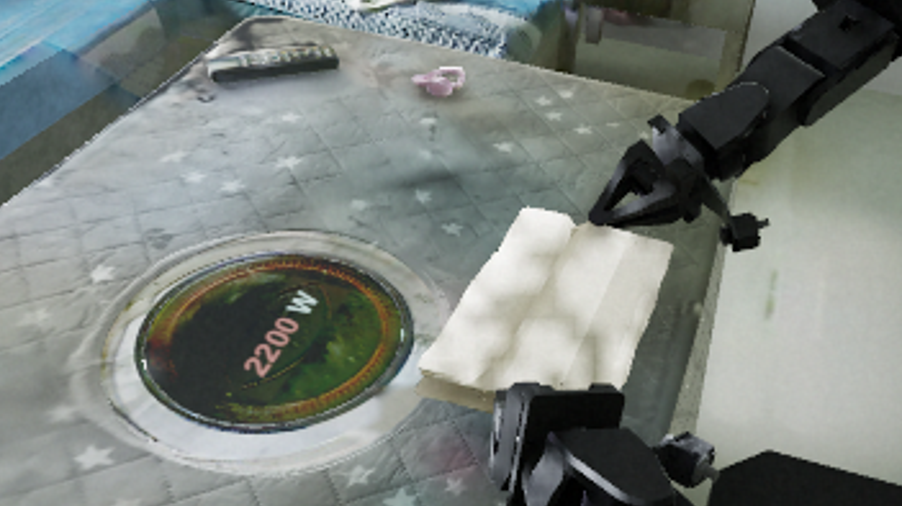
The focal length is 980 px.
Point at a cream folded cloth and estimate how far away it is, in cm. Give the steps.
Location: (564, 330)
Edge pixels: (462, 297), (637, 344)
Span in pixels = sqrt((637 - 462)^2 + (344 - 297)^2) = 181 px
Physical span: about 14.0 cm
Depth = focal length * physical span / span in pixels = 980 * 14.0 / 181 = 75.8 cm
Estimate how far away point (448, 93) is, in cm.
119.1
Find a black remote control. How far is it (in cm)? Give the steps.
Location: (327, 55)
Edge pixels: (208, 72), (338, 56)
Span in pixels = sqrt((338 - 208)^2 + (72 - 56)^2) = 131 px
Physical span: about 15.6 cm
Depth = focal length * physical span / span in pixels = 980 * 15.6 / 131 = 116.7 cm
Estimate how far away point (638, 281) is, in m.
0.826
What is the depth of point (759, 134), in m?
0.900
